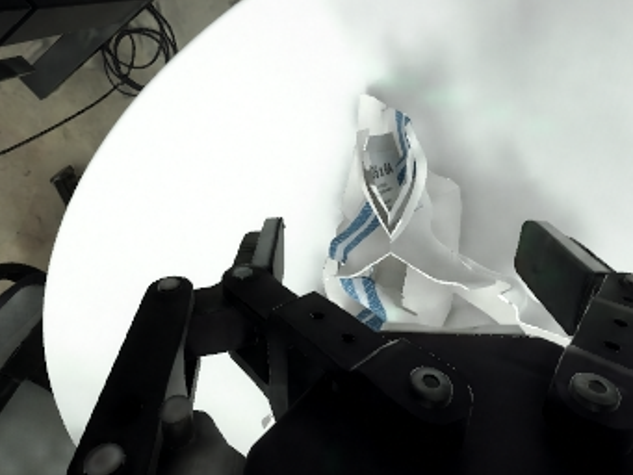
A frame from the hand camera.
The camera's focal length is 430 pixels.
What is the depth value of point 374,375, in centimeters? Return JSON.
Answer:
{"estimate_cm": 7.3}
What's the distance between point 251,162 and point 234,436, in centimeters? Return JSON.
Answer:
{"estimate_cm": 30.6}
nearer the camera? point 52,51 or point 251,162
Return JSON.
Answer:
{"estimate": "point 251,162"}
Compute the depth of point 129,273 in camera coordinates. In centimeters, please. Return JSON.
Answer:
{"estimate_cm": 34.5}
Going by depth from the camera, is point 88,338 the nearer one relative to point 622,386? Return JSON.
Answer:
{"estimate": false}
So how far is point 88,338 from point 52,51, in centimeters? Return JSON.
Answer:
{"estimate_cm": 75.4}
